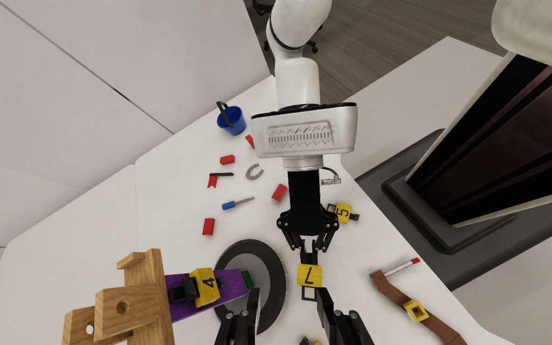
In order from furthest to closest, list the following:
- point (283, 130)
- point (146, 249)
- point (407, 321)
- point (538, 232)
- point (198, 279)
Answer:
1. point (538, 232)
2. point (146, 249)
3. point (407, 321)
4. point (198, 279)
5. point (283, 130)

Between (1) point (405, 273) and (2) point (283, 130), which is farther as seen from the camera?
(1) point (405, 273)

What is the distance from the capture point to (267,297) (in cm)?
31.9

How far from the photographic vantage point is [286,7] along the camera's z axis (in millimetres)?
187

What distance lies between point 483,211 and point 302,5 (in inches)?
25.56

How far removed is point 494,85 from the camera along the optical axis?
0.312 metres

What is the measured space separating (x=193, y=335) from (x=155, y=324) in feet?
0.961

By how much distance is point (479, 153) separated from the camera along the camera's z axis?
39.7 cm

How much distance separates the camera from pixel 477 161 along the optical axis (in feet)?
1.346

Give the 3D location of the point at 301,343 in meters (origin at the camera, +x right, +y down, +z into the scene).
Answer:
(0.041, 0.281, 0.296)

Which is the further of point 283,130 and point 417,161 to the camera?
point 417,161

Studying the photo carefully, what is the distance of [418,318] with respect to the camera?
0.826 ft

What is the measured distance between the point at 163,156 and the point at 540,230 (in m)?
1.269

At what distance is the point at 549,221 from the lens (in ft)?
1.899

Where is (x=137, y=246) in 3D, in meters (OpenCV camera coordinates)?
(-0.386, 0.206, 0.500)

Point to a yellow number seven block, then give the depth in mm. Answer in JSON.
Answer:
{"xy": [308, 273], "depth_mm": 268}

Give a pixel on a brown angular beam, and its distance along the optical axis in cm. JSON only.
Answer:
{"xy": [437, 325], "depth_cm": 25.4}

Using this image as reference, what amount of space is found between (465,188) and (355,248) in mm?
395

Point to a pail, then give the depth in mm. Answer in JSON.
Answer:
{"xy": [233, 122], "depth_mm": 584}

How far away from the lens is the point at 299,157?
0.228m
